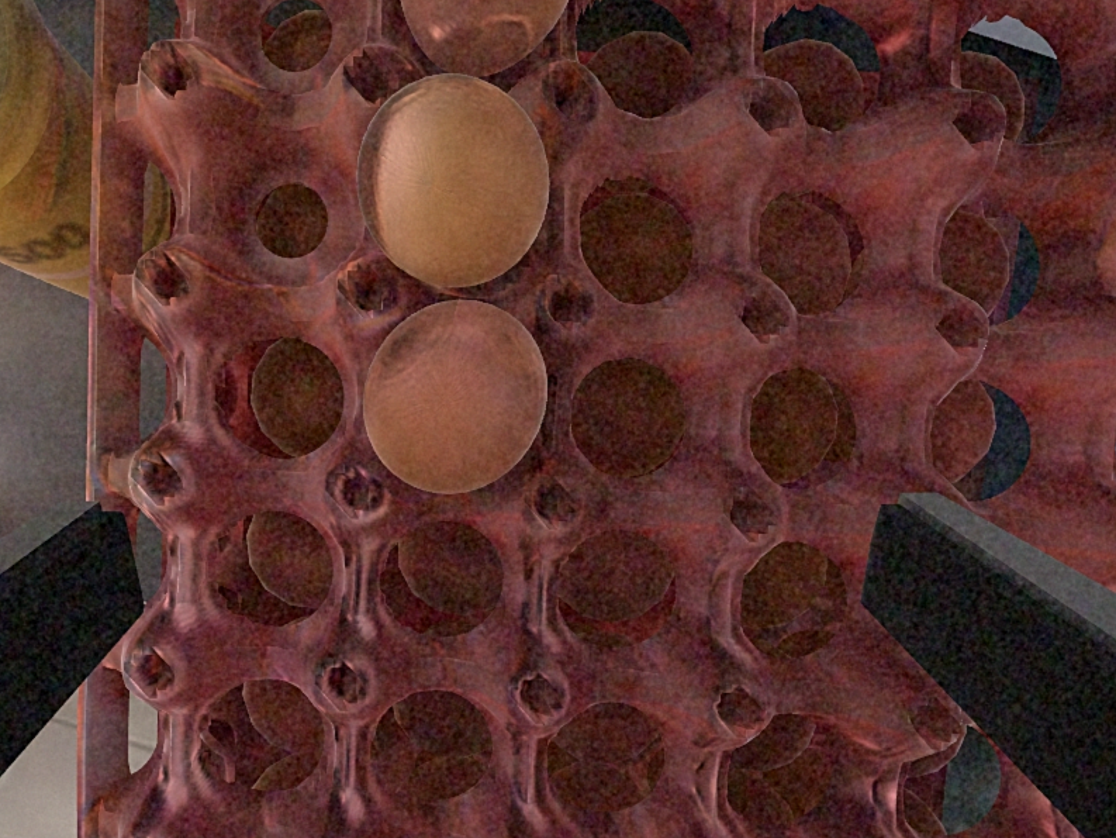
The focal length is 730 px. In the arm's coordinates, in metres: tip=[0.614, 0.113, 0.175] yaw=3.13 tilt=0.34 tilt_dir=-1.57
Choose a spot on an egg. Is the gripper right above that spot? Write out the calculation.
Egg: pixel (473, 180)
Where the gripper would land: (498, 512)
Offset right in the image ≈ -0.005 m
Offset up in the image ≈ 0.069 m
Image right, in the arm's axes = (cos(yaw), sin(yaw)) = (cos(3.13), sin(3.13)) = (-1.000, 0.012)
Image up, in the arm's axes = (-sin(yaw), cos(yaw)) = (-0.012, -1.000)
Move = offset right × image right + offset up × image up = -0.005 × (-1.000, 0.012) + 0.069 × (-0.012, -1.000) = (0.004, -0.069) m
Target = tip + move = (0.614, 0.113) + (0.004, -0.069) = (0.618, 0.044) m
Length of the move = √(0.004² + (-0.069)²) = 0.069 m
Lined up (within 0.02 m)? 0.069 ≥ 0.02, so no
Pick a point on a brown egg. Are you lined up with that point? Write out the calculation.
Brown egg: pixel (435, 413)
Where the gripper would land: (498, 512)
Offset right in the image ≈ -0.013 m
Offset up in the image ≈ 0.022 m
Image right, in the arm's axes = (cos(yaw), sin(yaw)) = (cos(3.13), sin(3.13)) = (-1.000, 0.012)
Image up, in the arm's axes = (-sin(yaw), cos(yaw)) = (-0.012, -1.000)
Move = offset right × image right + offset up × image up = -0.013 × (-1.000, 0.012) + 0.022 × (-0.012, -1.000) = (0.013, -0.022) m
Target = tip + move = (0.614, 0.113) + (0.013, -0.022) = (0.627, 0.091) m
Length of the move = √(0.013² + (-0.022)²) = 0.026 m
Lined up (within 0.02 m)? 0.026 ≥ 0.02, so no
